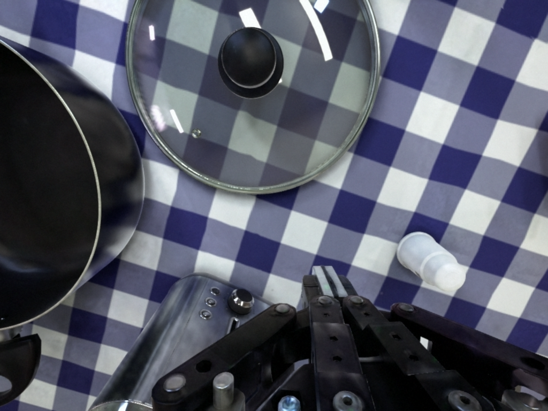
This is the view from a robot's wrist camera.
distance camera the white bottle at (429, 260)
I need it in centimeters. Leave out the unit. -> 28.4
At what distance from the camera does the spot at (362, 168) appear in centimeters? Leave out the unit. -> 31.9
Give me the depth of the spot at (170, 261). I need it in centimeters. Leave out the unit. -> 34.5
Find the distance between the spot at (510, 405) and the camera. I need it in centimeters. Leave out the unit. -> 8.1
